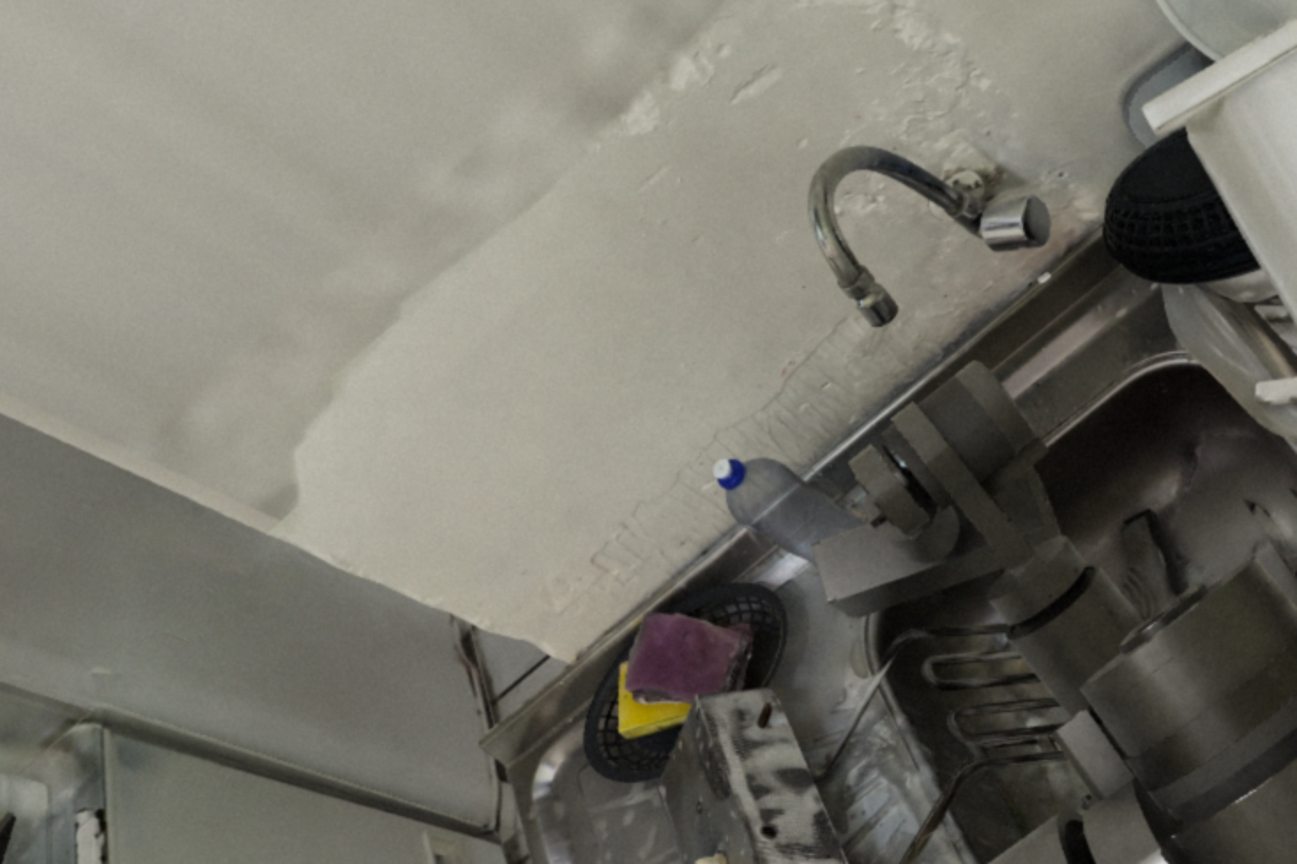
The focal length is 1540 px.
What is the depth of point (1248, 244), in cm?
112.8
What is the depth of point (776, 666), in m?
1.361
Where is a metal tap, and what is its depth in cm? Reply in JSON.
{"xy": [958, 188], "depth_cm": 127.2}
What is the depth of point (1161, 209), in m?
1.192
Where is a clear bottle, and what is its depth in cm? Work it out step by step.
Position in the image: (801, 515)
Edge pixels: (770, 542), (810, 485)
Apparent span = √((810 − 770)² + (542 − 485)²) = 70 px
True span ≈ 5.8 cm
Distance = focal length × true span ÷ apparent span = 1540 × 5.8 ÷ 70 = 127.6 cm
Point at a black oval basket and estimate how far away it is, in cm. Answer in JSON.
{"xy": [762, 658], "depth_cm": 142.1}
